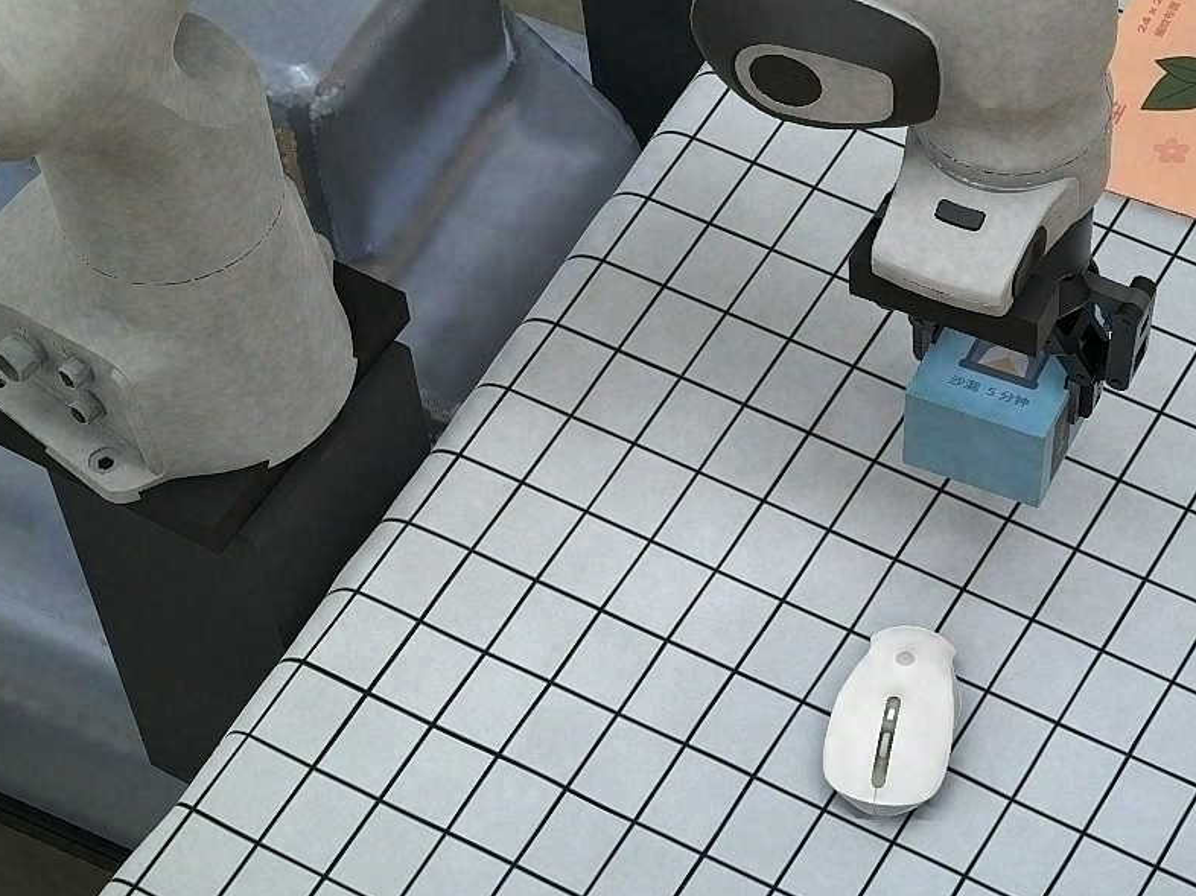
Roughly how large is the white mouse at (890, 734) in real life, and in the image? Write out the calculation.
Actual size ≈ 9.8 cm
Endpoints: (870, 815), (917, 627)
Size in pixels = √((917 − 870)² + (815 − 627)²) = 194 px
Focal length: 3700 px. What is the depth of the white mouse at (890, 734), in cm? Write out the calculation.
Distance = focal length × actual size / size in pixels = 3700 × 9.8 / 194 = 186.9 cm
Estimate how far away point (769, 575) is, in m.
1.837
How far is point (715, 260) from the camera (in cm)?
195.9
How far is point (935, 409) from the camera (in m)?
1.750
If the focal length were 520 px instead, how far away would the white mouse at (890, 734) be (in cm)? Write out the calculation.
Distance = focal length × actual size / size in pixels = 520 × 9.8 / 194 = 26.3 cm
